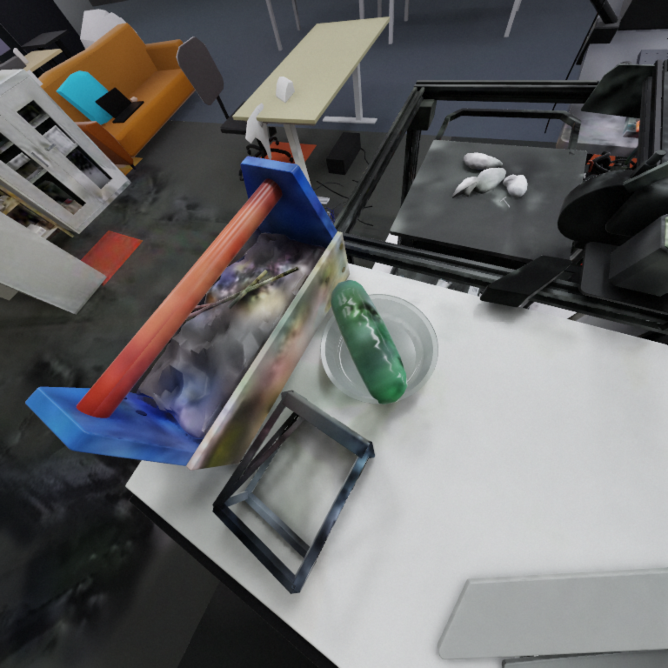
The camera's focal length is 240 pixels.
At what distance from the camera does the green cylinder @ [373, 327] appear (centimeters)? No need to be exact. Depth: 21 cm.
Roughly how far is point [420, 280] from the tool box @ [245, 293] in the actual scene (centimeters)? No need to be exact. ~63 cm
Distance of the tool box @ [245, 293] from the lens (centimeters)? No need to be exact. Around 23 cm.
How far is point [420, 280] from me, looking through this camera (centimeters)? No need to be exact. Its depth is about 74 cm.
Depth to point [214, 345], please. Measure in centimeters. No need to be exact. The depth is 23 cm.
Tell me the distance from the camera to point [310, 617]. Measure in centimeters. No need to be exact. That's 18 cm.
